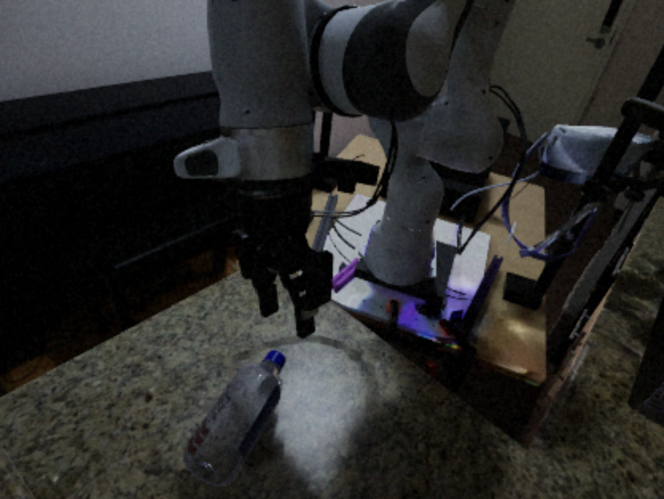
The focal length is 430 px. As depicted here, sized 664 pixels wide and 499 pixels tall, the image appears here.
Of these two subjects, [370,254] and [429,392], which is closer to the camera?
[429,392]

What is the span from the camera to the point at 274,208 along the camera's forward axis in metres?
0.419

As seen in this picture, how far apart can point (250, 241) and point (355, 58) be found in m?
0.234

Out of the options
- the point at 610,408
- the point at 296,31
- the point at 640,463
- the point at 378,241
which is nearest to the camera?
the point at 296,31

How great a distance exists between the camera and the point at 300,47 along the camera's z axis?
38.1cm

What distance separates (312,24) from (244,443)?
1.500 feet

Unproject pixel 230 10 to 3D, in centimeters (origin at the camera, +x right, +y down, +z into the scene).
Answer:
(-8.0, -19.2, 35.6)

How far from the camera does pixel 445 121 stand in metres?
0.718

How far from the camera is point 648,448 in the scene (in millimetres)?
604

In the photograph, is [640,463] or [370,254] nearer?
[640,463]

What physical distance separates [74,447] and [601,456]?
69.8 centimetres

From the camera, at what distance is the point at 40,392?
1.955 feet

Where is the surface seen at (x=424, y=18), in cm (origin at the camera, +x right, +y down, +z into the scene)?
(7.8, -19.2, 35.6)

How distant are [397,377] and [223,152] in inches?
17.25

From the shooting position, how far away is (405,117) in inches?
15.46

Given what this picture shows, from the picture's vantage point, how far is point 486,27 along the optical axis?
669 millimetres

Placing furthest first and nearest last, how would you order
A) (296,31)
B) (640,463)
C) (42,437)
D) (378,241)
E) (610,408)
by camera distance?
(378,241), (610,408), (640,463), (42,437), (296,31)

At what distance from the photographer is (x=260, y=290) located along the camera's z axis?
0.509 m

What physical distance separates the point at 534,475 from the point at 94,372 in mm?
618

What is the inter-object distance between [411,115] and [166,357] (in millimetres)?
498

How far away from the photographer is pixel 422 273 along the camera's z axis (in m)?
0.939

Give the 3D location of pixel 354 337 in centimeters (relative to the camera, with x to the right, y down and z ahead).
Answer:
(4.1, 14.6, 72.1)
